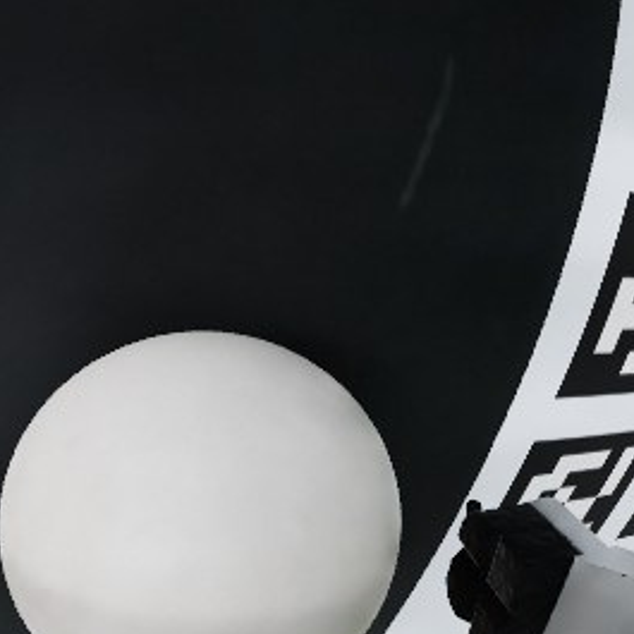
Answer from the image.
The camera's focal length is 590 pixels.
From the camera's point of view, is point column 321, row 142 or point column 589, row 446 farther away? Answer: point column 589, row 446
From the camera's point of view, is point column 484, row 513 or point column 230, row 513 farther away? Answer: point column 484, row 513
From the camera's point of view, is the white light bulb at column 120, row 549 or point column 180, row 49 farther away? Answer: point column 180, row 49
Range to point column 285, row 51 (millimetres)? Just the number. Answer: 81
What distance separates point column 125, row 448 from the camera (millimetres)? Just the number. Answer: 61
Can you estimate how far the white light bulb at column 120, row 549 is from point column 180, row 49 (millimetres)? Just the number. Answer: 66
